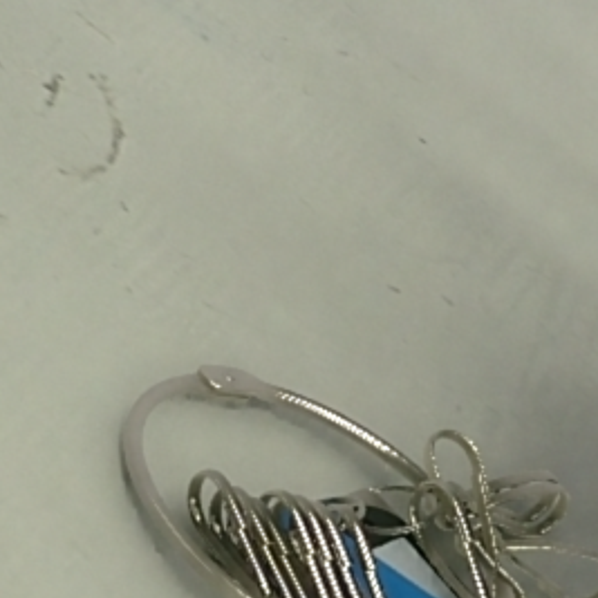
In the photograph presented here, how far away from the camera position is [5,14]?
2.573ft

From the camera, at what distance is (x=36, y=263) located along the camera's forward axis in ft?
2.348

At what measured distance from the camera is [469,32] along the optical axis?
930mm

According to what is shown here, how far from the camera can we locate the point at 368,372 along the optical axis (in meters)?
0.764

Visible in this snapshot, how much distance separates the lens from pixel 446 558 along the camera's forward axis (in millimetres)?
727

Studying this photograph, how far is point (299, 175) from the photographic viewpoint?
0.812m

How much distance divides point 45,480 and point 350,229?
16.4 centimetres

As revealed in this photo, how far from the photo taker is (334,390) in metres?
0.750

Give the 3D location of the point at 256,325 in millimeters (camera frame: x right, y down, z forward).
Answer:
(-9, 5, 750)

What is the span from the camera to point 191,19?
0.838m

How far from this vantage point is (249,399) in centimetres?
72.6

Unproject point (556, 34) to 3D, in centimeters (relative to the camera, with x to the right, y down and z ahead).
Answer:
(6.6, -6.8, 96.4)

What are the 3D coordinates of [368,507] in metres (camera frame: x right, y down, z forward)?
(0.013, 0.040, 0.709)
